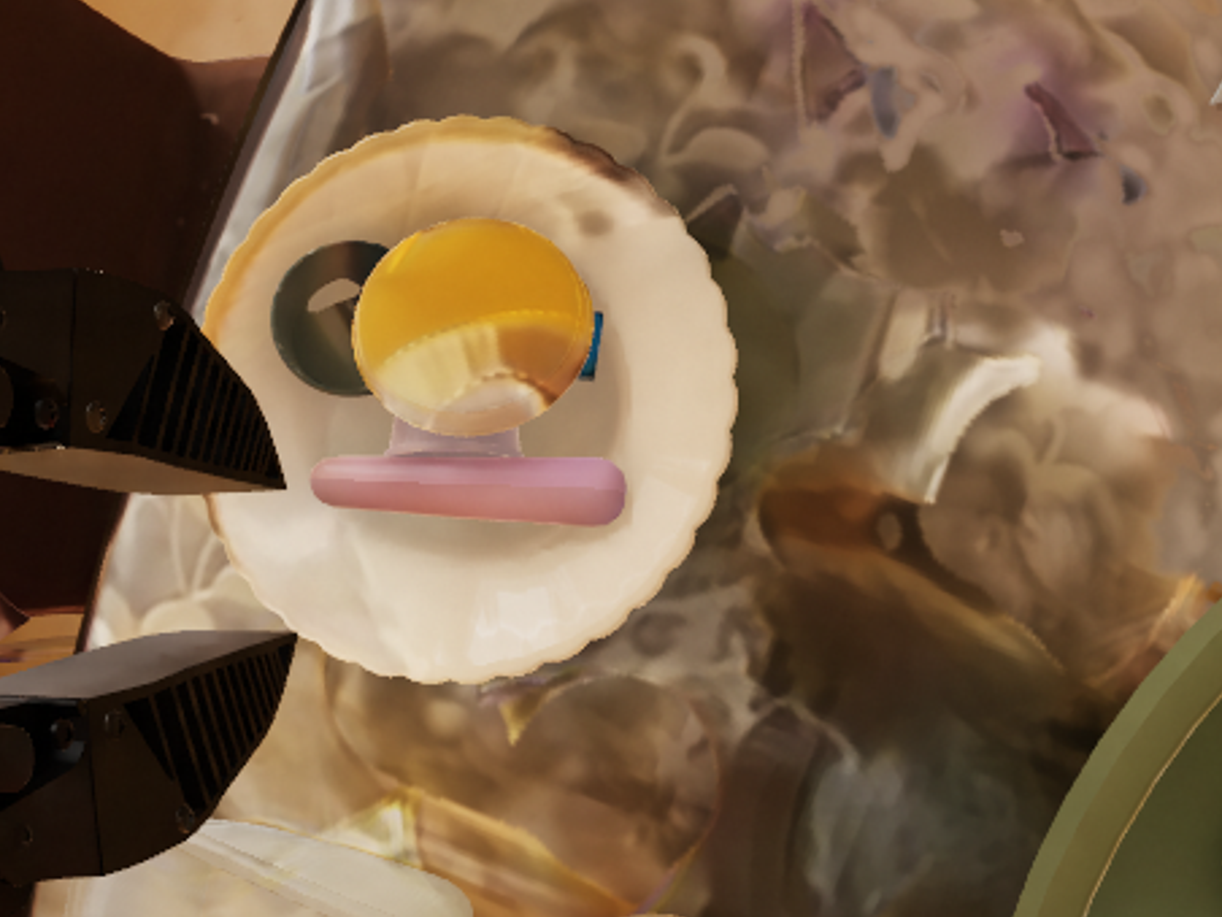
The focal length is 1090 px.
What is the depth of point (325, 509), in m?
0.30
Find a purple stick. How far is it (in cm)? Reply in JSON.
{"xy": [493, 488], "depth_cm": 28.6}
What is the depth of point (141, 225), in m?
0.60
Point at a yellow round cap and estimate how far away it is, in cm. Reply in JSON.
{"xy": [490, 315], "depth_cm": 27.9}
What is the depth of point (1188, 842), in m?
0.31
